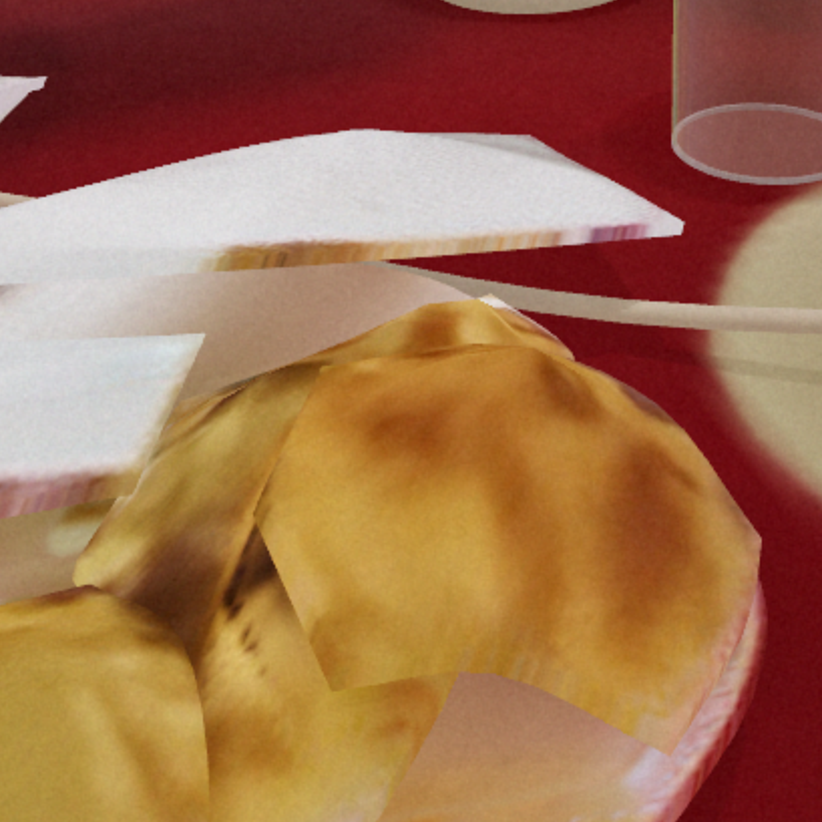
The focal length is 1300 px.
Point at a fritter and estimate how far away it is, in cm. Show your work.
Location: (555, 593)
Edges: (263, 486), (757, 581)
Size in the image = √((757 - 263)² + (581 - 486)²) = 503 px
True size ≈ 7.7 cm
Distance from the camera = focal length · true size / size in the image = 1300 · 7.7 / 503 = 19.9 cm
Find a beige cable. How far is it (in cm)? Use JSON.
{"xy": [547, 302], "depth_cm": 29.8}
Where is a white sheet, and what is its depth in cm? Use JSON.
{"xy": [175, 201], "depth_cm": 29.3}
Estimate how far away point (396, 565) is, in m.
0.193
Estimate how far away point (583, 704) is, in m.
0.184
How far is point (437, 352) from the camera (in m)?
0.227
